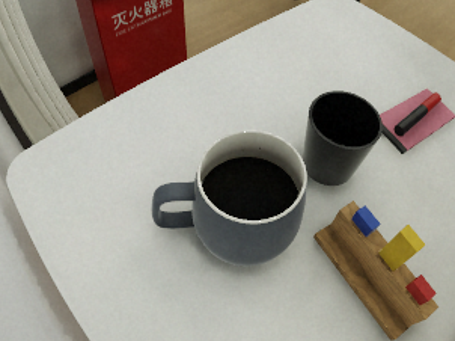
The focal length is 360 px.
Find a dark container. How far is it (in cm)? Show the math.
Position in the image: (333, 130)
Edge pixels: (335, 185), (350, 92)
Apparent span = sqrt((350 - 335)^2 + (185 - 92)^2) = 94 px
True span ≈ 9.1 cm
Distance from the camera = focal length * true span / apparent span = 360 * 9.1 / 94 = 34.9 cm
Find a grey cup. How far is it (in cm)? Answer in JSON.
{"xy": [243, 224], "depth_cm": 23.1}
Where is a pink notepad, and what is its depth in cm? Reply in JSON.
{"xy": [390, 118], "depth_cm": 40.6}
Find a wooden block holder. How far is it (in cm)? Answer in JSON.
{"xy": [401, 308], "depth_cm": 24.4}
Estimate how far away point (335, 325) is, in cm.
26.0
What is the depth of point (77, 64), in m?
1.39
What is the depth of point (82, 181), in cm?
34.1
